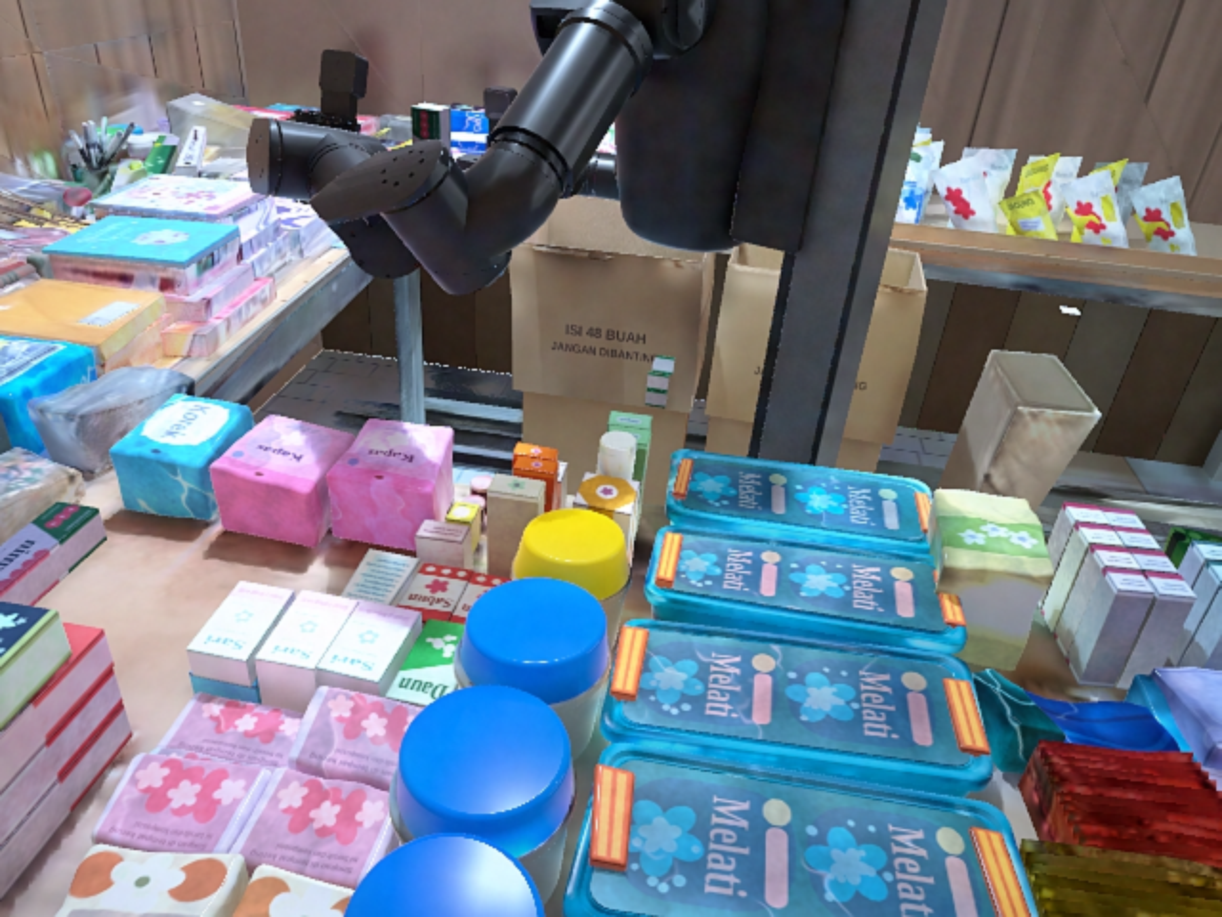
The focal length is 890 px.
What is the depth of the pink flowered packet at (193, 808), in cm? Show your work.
Real size ≈ 9.2 cm
Edges: (110, 798), (251, 815)
Apparent size = sqrt((251 - 110)^2 + (815 - 798)^2) = 142 px
Depth = focal length * real size / apparent size = 890 * 9.2 / 142 = 57.7 cm
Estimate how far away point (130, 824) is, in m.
0.556
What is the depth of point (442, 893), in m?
0.445
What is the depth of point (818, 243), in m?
1.031
